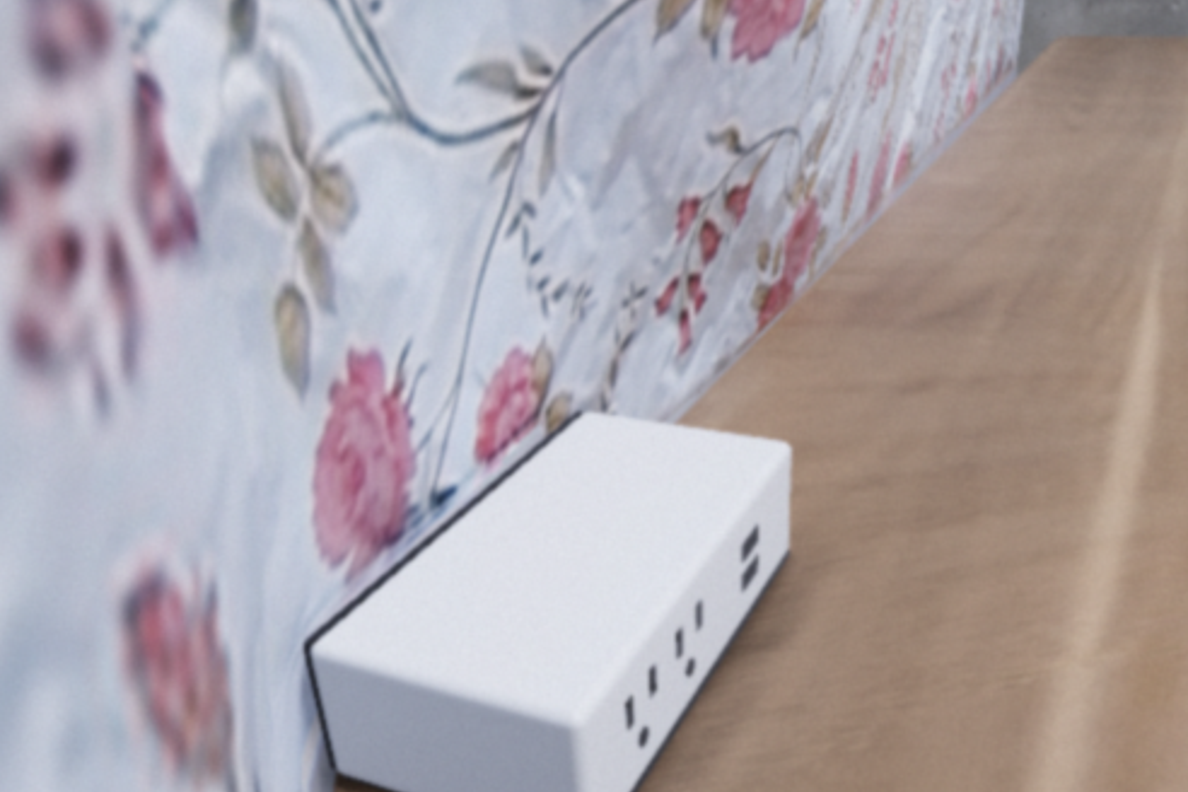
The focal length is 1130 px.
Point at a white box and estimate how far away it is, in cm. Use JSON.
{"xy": [469, 713], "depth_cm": 24.5}
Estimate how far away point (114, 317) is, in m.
0.173
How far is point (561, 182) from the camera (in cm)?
34.1
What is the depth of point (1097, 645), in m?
0.317
